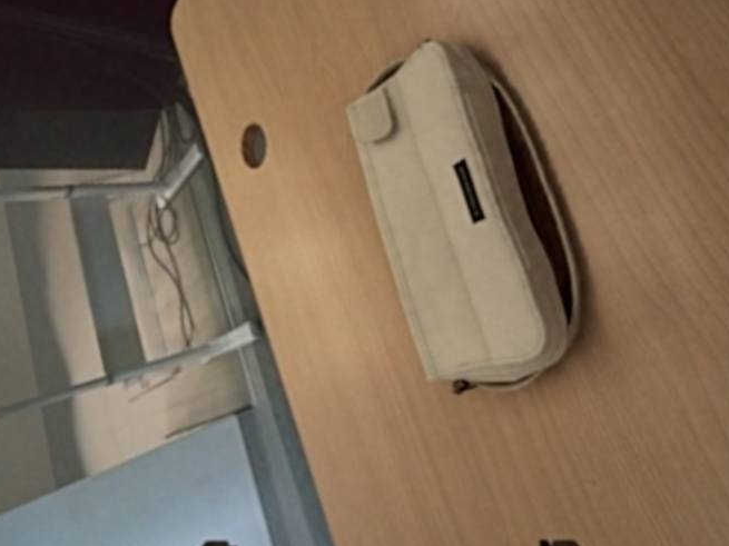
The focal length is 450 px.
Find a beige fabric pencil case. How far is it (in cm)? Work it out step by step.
Pixel: (451, 205)
Opposite edges: (415, 52), (522, 385)
Span in the image = √((522 - 415)² + (385 - 52)²) = 350 px
True span ≈ 22.0 cm
Distance from the camera = focal length · true span / span in the image = 450 · 22.0 / 350 = 28.3 cm
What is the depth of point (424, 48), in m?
0.294
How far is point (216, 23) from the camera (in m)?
0.530
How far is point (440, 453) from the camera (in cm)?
35.4
